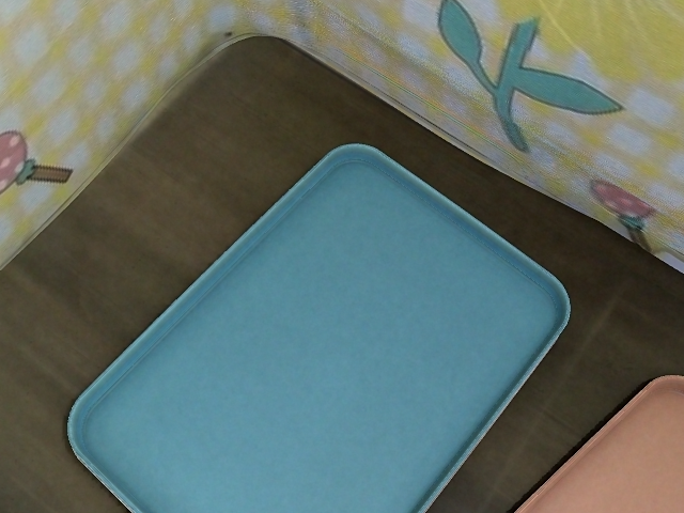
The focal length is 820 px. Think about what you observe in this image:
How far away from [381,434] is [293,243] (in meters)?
0.15

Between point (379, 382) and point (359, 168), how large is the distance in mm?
171

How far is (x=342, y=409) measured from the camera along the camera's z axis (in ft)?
1.81

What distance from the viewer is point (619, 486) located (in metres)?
0.56

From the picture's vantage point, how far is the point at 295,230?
60.9 cm

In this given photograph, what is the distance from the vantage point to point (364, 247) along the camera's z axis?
23.82 inches

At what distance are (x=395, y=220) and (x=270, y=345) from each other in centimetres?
13.4

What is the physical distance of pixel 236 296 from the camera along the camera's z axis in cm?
58.5

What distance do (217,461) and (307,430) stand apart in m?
0.06

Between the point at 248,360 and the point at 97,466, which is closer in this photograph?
the point at 97,466

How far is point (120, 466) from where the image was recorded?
0.53 metres

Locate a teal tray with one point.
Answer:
(358, 325)

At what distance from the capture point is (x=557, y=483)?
0.55 metres

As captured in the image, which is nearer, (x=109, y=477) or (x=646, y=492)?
(x=109, y=477)

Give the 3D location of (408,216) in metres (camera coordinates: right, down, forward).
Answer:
(0.050, -0.030, 0.618)

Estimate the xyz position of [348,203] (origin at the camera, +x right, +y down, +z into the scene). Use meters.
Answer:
(0.005, -0.040, 0.621)

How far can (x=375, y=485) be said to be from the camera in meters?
0.53

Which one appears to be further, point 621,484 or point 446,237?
point 446,237
